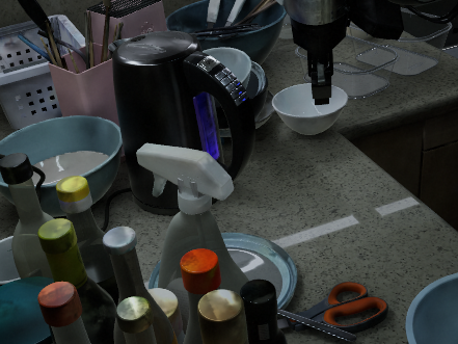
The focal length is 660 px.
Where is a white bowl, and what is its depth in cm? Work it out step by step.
Position in the image: (321, 117)
Opposite edges: (274, 109), (343, 109)
Apparent span = 343 - 274 = 69 px
Real span: about 11.4 cm
Distance from the camera = focal length * real span / apparent span = 660 * 11.4 / 69 = 109.0 cm
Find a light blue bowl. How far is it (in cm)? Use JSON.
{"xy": [451, 303], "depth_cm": 69.6}
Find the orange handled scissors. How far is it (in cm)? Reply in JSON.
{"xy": [329, 305], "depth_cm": 77.4}
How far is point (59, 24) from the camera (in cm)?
145.5
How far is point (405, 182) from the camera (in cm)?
127.7
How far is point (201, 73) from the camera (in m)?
0.868
